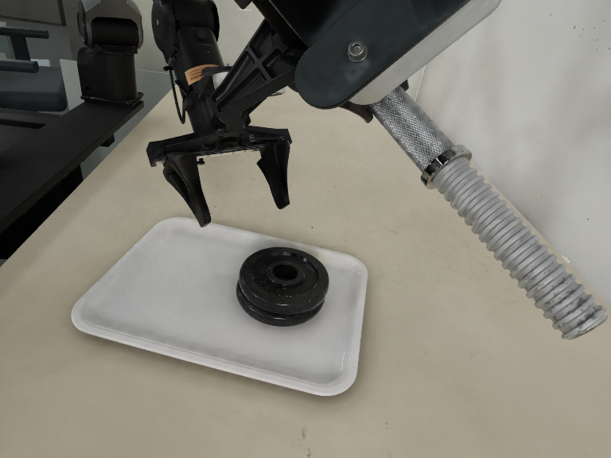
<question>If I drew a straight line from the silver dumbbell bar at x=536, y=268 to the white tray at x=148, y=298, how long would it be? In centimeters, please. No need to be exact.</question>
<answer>34</answer>
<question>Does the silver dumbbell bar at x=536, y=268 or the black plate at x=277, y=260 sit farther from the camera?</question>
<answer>black plate</answer>
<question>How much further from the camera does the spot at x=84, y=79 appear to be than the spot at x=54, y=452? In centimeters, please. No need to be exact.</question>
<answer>46</answer>
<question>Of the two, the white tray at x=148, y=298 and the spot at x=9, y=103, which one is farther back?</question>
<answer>spot at x=9, y=103</answer>
